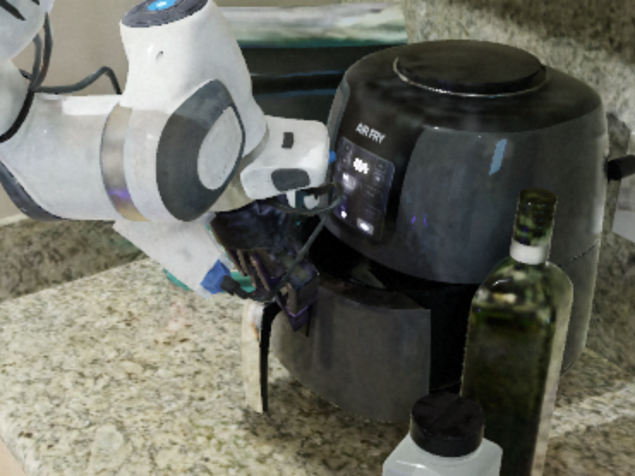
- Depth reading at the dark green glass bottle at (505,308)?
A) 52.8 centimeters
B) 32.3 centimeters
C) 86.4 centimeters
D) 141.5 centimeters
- C
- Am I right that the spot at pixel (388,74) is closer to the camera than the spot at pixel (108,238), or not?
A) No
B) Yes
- B
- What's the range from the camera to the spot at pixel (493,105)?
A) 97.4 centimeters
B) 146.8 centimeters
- A
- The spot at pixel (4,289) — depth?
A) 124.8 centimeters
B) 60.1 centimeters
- A
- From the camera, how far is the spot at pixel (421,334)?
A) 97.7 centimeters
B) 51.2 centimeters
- A
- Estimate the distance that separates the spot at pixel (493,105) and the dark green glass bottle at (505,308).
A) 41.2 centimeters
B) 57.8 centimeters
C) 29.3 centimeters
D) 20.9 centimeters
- D
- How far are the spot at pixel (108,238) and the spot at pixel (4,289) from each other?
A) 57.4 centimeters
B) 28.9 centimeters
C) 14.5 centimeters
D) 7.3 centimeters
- C
